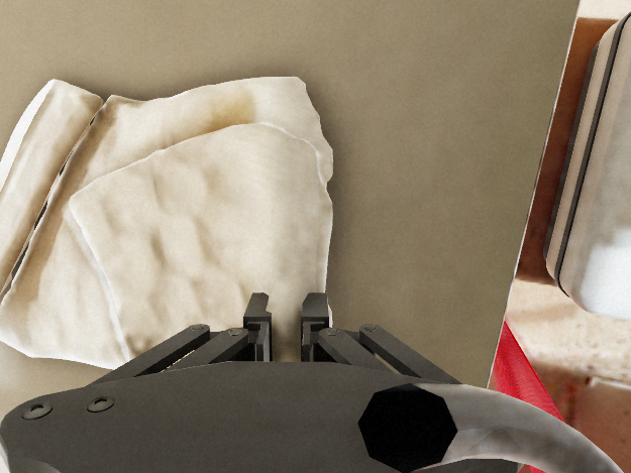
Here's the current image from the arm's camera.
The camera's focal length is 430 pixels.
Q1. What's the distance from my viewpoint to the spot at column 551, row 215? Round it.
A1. 93 centimetres

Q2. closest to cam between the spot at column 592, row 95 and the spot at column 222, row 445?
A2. the spot at column 222, row 445

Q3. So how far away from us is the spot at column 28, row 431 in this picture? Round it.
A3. 7 centimetres

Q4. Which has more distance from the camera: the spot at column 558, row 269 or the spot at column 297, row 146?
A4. the spot at column 558, row 269

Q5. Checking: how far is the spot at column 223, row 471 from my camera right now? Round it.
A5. 6 centimetres

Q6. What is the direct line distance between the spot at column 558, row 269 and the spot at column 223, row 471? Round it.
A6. 87 centimetres

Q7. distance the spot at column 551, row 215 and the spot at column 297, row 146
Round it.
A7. 95 centimetres

